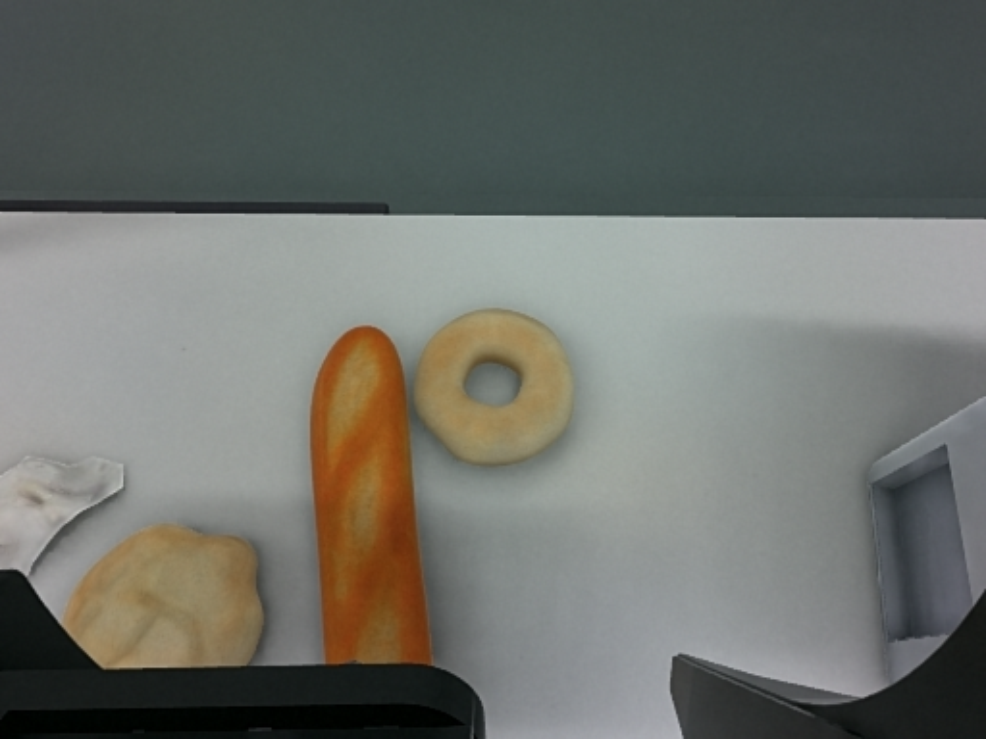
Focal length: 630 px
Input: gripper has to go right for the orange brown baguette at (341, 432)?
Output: No
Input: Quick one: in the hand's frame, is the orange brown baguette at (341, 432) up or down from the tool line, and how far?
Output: Down 5.5 cm
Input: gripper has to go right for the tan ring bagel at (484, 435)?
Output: No
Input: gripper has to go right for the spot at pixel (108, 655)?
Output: No
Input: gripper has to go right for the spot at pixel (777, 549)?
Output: Yes
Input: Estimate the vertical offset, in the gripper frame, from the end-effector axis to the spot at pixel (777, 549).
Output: Down 12.5 cm
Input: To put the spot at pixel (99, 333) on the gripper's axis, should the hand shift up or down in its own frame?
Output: Down
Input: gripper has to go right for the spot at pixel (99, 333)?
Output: No
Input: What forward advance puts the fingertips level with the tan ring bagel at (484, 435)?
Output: 22.4 cm
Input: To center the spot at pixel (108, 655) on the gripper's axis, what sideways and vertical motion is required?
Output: Left 20.0 cm / down 13.0 cm
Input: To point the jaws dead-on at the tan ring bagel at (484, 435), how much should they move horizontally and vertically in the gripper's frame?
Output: Left 1.4 cm / down 6.3 cm
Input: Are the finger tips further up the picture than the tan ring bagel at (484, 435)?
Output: No
